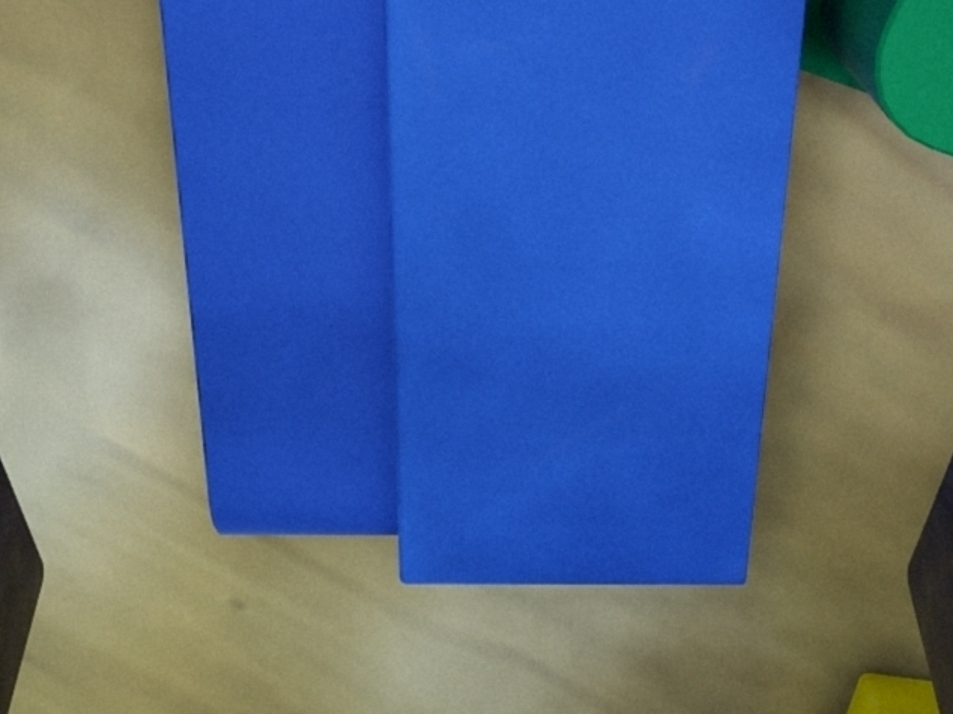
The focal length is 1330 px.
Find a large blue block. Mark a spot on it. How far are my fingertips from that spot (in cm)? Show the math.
Where the fingertips would meet: pixel (473, 410), depth ≈ 13.6 cm
Large blue block: pixel (390, 293), depth ≈ 13.2 cm
Forward = object depth - fingertip depth = 13.2 - 13.6 = -0.4 cm
Right of the fingertips ≈ -0.8 cm
Down from the fingertips ≈ -1.2 cm
Distance = sqrt(forward^2 + right^2 + down^2) = sqrt((-0.4)^2 + (-0.8)^2 + (-1.2)^2) = 1.5 cm
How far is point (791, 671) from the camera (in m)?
0.191
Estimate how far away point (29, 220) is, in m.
0.162
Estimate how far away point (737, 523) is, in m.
0.142
